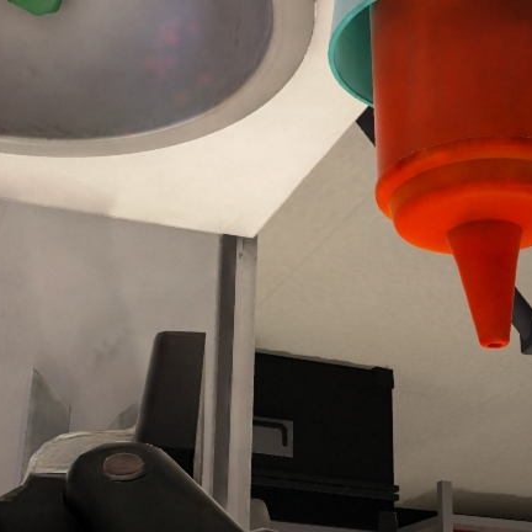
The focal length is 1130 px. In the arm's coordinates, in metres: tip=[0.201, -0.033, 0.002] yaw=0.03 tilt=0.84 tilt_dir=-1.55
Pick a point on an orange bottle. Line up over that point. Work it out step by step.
Orange bottle: at (520, 168)
Spot straight below the gripper: (412, 192)
Error right in the picture: about 0.016 m
Error up in the picture: about 0.008 m
Picture right, in the arm's axes = (cos(yaw), sin(yaw)) = (cos(0.03), sin(0.03)) = (1.000, 0.030)
Picture up, in the arm's axes = (-sin(yaw), cos(yaw)) = (-0.030, 1.000)
Move = error right * picture right + error up * picture up = 0.016 * (1.000, 0.030) + 0.008 * (-0.030, 1.000) = (0.016, 0.008) m
Target = tip + move = (0.201, -0.033) + (0.016, 0.008) = (0.217, -0.025) m
Length of the move = sqrt(0.016^2 + 0.008^2) = 0.018 m
Lined up before the move (within 0.02 m)? 0.018 < 0.02, so yes
